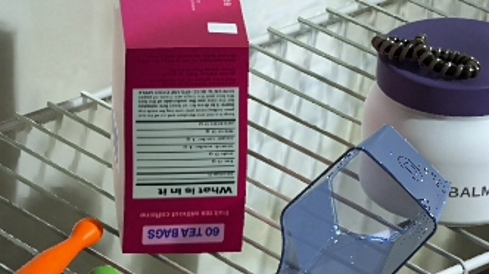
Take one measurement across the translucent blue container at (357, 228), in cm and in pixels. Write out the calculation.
Actual span ~ 6.6 cm
Endpoints: (310, 182), (399, 270)
Span in the image = sqrt((399 - 310)**2 + (270 - 182)**2) = 125 px
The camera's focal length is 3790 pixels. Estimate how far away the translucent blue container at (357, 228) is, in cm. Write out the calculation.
Distance from the camera = focal length * actual span / span in the image = 3790 * 6.6 / 125 = 200.1 cm
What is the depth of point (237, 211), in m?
2.057
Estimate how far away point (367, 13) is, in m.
2.440
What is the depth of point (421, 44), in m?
2.076
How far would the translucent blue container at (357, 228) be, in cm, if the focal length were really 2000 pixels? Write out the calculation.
Distance from the camera = focal length * actual span / span in the image = 2000 * 6.6 / 125 = 105.6 cm
